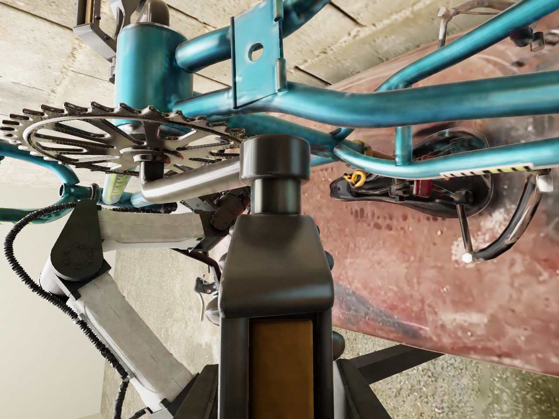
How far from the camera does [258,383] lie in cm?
7.2

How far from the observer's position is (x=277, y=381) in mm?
72

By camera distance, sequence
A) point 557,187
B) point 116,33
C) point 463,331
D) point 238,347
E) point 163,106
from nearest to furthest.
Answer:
point 238,347
point 163,106
point 116,33
point 557,187
point 463,331

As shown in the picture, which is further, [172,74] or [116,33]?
[116,33]

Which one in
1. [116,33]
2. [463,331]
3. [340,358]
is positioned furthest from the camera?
[463,331]

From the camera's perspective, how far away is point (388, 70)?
2.183ft

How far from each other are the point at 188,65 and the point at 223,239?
838mm

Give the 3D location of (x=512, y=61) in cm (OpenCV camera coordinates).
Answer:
(34.2, -21.7, 50.7)

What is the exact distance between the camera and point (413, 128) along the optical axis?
0.61 m

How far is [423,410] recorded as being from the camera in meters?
1.27

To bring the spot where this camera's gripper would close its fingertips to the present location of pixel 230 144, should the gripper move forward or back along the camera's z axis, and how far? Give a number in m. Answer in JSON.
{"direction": "forward", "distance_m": 0.134}

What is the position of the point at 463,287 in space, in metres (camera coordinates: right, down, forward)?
(0.280, 0.119, 0.527)

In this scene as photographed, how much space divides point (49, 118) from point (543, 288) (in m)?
0.56

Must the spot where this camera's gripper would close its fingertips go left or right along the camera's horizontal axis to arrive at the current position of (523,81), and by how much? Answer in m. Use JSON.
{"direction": "right", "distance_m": 0.100}

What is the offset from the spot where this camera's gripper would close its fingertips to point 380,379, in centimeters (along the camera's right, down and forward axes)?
(21.9, 32.2, 65.5)

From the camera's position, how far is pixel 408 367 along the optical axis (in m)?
0.83

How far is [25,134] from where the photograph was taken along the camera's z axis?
204 millimetres

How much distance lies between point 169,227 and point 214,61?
420 mm

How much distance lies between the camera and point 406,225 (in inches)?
23.88

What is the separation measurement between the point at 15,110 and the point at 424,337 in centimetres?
148.6

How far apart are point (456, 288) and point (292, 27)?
481mm

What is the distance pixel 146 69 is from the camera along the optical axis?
234 millimetres

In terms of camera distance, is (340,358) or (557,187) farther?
(557,187)

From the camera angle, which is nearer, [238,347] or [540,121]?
[238,347]

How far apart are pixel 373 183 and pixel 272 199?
54.8 cm

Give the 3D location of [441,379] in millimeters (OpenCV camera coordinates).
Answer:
(576, 607, 1232)

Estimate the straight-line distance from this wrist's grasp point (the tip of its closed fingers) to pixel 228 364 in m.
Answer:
0.04
